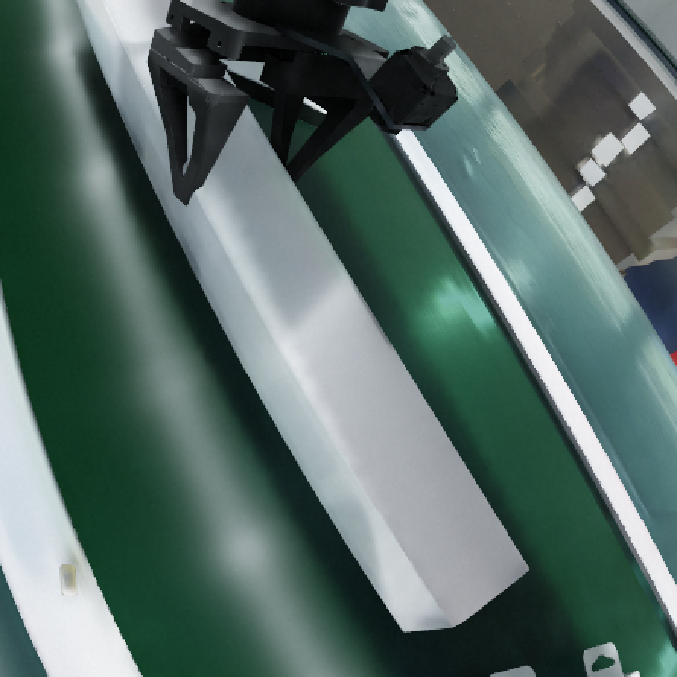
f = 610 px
Give the 3D distance separating the surface at x=489, y=583 and the surface at x=235, y=200. (Unit: inches) A rough figure will do.
About 9in, straight-line.
Please report the distance between the lens and the surface at x=317, y=273. (Unit: inches) A rough figure will do.
12in from the camera.
i need the depth for the surface at x=235, y=200
(Unit: inches) A rough figure will do.
12in from the camera.
Looking at this photo, what's the depth of the surface at x=489, y=583? (Unit: inches) A rough figure will do.
Roughly 11in.
camera to the surface at x=238, y=54 distance pls
(Unit: inches) A rough figure will do.
Approximately 9in.
